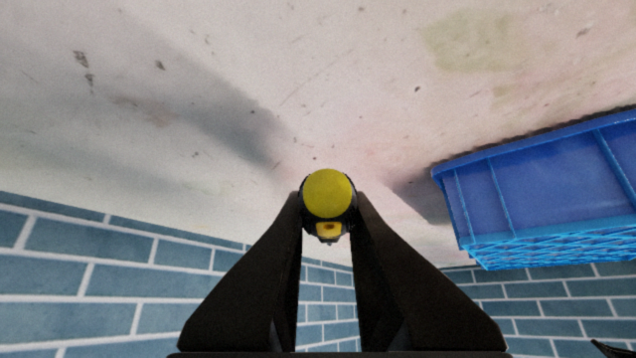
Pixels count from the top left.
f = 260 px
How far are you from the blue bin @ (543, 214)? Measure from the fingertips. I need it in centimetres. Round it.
14 cm

